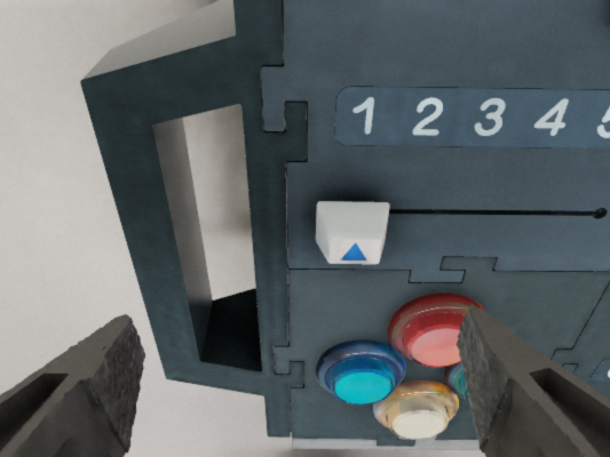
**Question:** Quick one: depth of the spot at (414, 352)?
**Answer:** 0.157 m.

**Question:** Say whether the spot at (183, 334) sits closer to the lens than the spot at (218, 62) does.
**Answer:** No.

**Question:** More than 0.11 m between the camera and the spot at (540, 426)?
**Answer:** No.

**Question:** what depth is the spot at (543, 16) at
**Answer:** 0.102 m.

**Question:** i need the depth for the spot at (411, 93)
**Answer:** 0.112 m.

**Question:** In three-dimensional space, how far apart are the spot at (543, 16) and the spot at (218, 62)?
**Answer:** 0.070 m.

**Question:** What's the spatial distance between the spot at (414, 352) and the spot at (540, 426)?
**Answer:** 0.085 m.

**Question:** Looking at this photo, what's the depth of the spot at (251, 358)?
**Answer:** 0.184 m.

